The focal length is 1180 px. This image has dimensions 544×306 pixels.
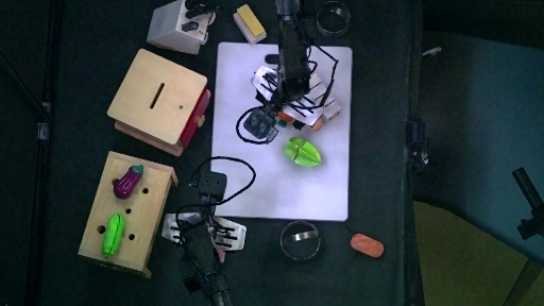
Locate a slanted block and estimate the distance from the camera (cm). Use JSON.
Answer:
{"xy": [162, 35], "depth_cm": 235.4}

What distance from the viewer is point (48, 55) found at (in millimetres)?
2438

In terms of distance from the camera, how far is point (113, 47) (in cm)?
243.7

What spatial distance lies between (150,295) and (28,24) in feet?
1.89

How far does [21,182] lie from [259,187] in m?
0.47

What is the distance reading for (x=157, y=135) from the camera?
2278 millimetres

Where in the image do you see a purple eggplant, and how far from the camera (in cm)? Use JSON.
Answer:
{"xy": [130, 184], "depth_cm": 220.8}

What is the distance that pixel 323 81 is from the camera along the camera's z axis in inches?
94.73

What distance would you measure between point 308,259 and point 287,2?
53.1 cm

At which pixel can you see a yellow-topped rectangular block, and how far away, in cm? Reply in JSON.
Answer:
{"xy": [248, 20], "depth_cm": 240.8}

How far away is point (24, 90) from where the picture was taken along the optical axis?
2134mm

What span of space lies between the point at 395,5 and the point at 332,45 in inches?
6.24

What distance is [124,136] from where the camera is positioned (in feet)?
7.85

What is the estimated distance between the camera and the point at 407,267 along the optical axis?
7.623 ft

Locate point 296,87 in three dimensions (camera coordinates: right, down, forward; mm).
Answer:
(46, -121, 2176)

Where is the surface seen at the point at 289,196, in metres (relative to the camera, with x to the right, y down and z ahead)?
(0.035, 0.086, 2.351)

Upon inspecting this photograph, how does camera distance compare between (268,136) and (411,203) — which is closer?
(268,136)

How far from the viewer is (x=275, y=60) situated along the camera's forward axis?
2.43 m

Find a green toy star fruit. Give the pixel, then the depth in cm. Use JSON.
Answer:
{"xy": [287, 150], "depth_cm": 234.4}

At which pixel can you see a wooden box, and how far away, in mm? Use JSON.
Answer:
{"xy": [157, 118], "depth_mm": 2286}

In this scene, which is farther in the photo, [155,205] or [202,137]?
[202,137]

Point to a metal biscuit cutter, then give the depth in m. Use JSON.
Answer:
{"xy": [312, 234], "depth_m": 2.269}
